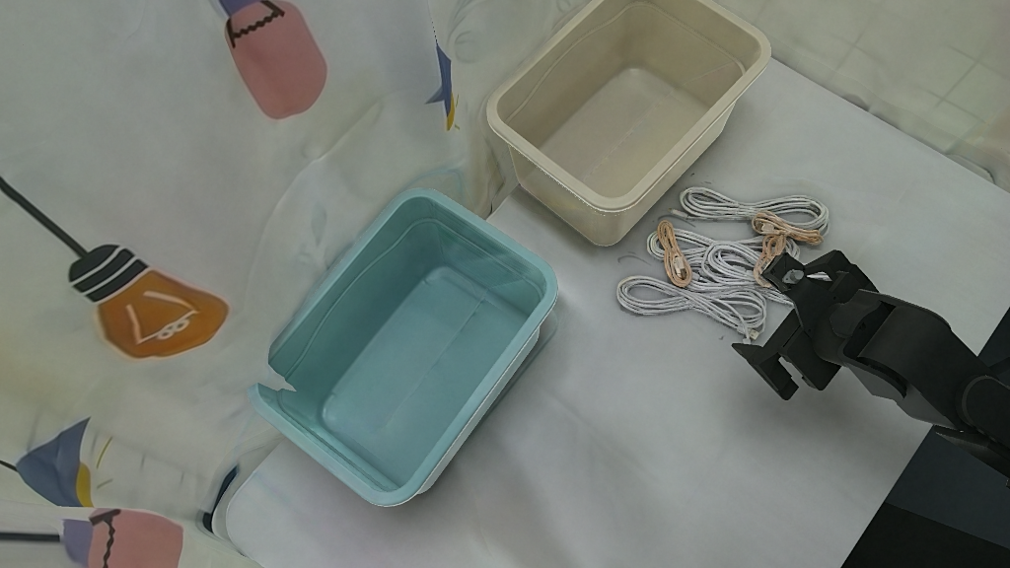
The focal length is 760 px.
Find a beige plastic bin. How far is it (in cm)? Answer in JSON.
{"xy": [601, 87], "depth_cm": 109.1}
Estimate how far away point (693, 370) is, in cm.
94.2
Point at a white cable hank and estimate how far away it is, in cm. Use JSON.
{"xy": [688, 287], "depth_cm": 96.8}
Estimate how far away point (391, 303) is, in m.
0.965
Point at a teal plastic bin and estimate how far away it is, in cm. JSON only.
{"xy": [431, 325], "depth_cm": 98.1}
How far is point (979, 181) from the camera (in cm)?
101.2
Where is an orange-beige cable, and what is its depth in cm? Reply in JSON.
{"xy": [778, 224], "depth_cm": 97.8}
